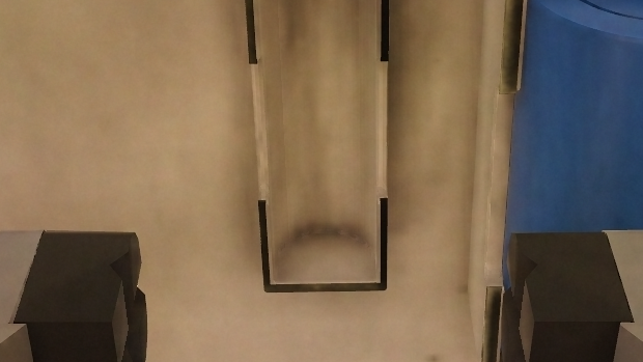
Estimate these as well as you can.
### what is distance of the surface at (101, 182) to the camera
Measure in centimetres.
18.4 cm

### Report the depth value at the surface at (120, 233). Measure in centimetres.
12.9 cm

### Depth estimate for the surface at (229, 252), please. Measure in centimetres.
19.1 cm

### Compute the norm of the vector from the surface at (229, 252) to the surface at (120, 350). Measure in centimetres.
7.1 cm

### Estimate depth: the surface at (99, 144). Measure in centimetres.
18.0 cm

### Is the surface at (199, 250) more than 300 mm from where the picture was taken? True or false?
false

